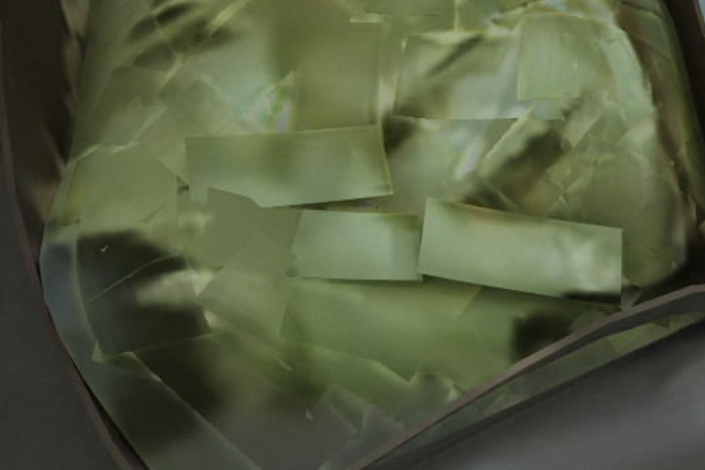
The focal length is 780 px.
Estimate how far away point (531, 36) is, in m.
0.184
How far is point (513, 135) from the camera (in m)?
0.185
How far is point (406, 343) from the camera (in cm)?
16.7
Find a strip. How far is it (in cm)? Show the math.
Pixel: (569, 268)
Edge pixels: (421, 235), (620, 268)
Size in the image = √((620 - 421)² + (268 - 235)²) = 202 px
Real size ≈ 4.5 cm
Depth = focal length · real size / size in the image = 780 · 4.5 / 202 = 17.4 cm
